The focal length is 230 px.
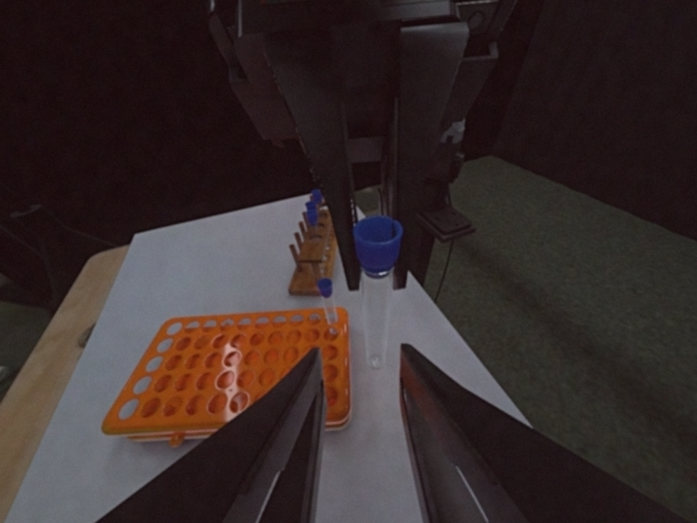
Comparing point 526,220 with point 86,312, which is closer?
point 86,312

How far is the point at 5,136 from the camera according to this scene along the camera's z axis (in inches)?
40.28

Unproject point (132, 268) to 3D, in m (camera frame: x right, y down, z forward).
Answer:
(-0.416, 0.014, 0.453)

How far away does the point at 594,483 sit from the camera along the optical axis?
0.098ft

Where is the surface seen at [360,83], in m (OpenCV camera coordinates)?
(0.005, -0.067, 0.086)

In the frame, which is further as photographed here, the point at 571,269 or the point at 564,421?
the point at 571,269

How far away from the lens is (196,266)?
444 millimetres

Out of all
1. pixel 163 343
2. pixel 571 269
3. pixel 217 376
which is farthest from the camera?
pixel 571 269

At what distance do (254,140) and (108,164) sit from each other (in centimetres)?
70.1

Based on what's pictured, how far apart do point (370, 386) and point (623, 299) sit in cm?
131.5

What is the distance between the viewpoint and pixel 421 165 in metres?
0.074

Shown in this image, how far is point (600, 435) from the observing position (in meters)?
0.641

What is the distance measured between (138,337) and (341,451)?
1.087 feet

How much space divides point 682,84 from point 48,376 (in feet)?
7.562

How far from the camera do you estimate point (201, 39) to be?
3.247 feet

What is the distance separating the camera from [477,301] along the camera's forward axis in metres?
0.995

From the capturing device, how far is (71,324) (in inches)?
15.38
